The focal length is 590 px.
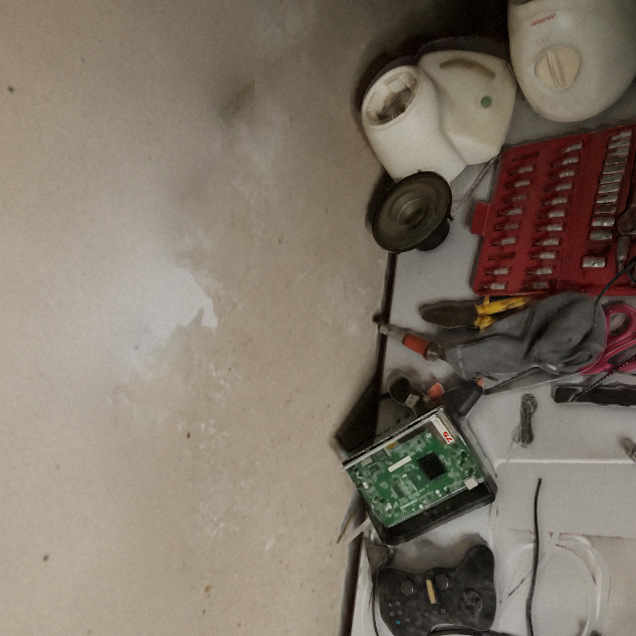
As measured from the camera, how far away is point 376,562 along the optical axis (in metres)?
0.79

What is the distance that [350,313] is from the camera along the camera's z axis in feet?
3.19

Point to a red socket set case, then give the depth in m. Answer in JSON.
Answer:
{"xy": [552, 174], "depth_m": 0.888}

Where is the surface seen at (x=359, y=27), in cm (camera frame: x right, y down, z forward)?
(6.8, -50.1, 110.9)

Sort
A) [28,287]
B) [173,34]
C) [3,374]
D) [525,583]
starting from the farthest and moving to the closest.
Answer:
[173,34]
[525,583]
[28,287]
[3,374]

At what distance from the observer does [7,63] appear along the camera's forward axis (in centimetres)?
58.3

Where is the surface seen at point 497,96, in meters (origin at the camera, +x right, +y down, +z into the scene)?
(0.259, -0.316, 0.926)

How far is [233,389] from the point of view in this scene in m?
0.74

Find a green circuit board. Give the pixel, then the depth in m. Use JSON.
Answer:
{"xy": [426, 452], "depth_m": 0.765}

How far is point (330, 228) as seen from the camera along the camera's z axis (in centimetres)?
96.1

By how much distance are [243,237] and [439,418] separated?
0.35m

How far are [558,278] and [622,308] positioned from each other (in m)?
0.09

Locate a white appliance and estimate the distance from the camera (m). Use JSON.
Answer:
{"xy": [596, 21], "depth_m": 0.784}

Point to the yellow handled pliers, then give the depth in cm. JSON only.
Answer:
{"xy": [451, 315], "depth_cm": 88.2}

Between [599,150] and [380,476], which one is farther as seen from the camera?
[599,150]

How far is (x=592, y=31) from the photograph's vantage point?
79.0cm

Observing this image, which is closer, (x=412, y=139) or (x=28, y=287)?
(x=28, y=287)

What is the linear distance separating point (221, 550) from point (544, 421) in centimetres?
43.1

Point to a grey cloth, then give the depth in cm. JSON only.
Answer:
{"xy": [528, 334], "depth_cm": 77.2}

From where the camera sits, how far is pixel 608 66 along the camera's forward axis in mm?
820

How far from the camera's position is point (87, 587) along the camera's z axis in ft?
1.78

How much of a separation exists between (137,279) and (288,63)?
0.47 metres
